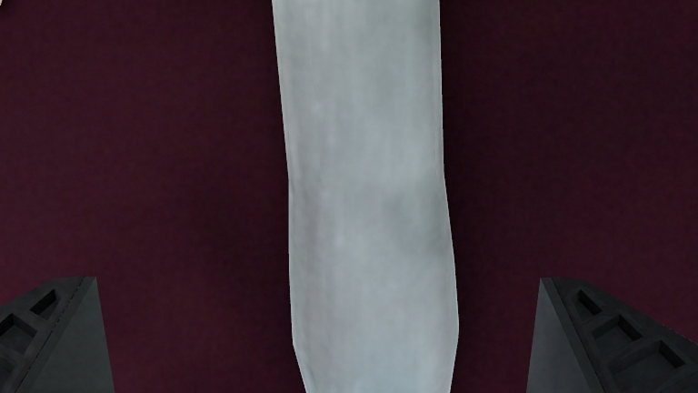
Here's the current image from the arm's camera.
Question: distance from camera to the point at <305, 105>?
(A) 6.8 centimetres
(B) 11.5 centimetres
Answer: B

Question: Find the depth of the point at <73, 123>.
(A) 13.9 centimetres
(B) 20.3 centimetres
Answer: A

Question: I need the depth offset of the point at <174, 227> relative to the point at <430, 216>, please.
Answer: 2.4 centimetres

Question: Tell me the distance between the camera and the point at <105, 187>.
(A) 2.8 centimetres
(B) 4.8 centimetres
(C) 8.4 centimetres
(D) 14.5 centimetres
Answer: D

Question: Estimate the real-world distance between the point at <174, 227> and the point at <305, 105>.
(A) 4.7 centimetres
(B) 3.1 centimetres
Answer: A

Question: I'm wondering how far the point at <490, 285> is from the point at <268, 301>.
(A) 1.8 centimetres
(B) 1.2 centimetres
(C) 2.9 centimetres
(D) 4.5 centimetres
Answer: D

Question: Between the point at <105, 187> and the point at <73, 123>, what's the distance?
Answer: 1.4 centimetres

